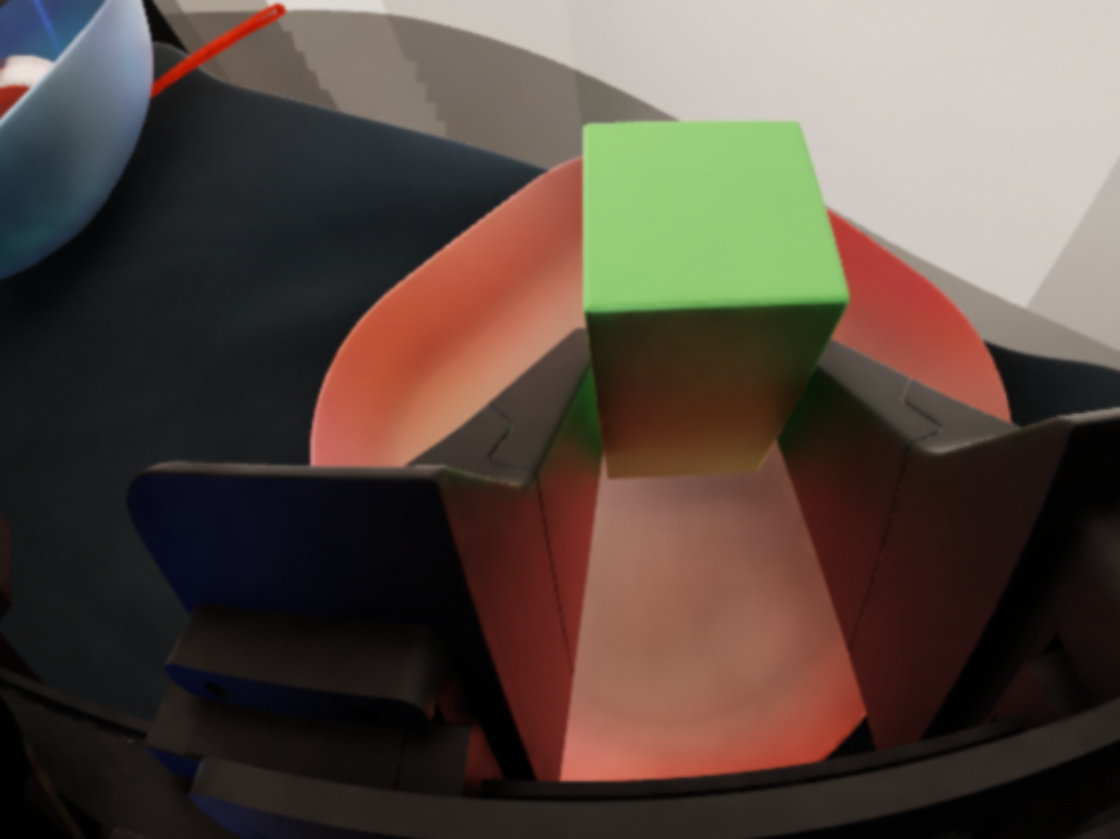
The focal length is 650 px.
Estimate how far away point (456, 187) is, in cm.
18.8
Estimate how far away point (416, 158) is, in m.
0.196
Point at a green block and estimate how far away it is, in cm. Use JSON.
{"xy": [695, 295], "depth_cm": 6.7}
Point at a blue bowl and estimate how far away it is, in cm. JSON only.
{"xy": [62, 132], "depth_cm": 13.9}
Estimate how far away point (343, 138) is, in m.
0.203
